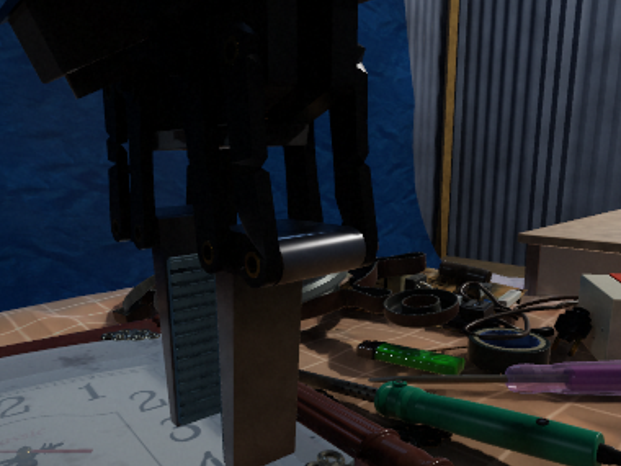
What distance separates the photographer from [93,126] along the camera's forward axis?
172.6cm

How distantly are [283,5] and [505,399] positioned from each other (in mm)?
316

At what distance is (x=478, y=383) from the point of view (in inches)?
14.31

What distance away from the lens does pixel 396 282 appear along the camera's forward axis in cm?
55.6

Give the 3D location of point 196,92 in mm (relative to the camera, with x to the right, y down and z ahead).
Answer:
(-27, -33, 126)

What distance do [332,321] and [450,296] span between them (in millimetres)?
131

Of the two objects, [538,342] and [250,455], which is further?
[538,342]

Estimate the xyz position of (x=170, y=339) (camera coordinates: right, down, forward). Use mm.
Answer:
(-47, 36, 170)

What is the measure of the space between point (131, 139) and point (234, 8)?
60 millimetres

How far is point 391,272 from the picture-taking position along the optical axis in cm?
54.5

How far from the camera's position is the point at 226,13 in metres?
0.121

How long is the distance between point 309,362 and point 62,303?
1.102 ft

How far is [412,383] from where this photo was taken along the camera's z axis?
365mm

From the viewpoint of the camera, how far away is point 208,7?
127 mm

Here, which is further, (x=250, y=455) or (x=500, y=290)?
(x=500, y=290)

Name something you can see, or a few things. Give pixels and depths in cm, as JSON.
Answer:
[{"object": "green lighter", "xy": [424, 357], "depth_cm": 39.8}, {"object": "green soldering iron", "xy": [422, 411], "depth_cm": 30.1}]

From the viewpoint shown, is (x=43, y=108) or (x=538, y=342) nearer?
(x=538, y=342)

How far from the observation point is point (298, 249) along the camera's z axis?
118 mm
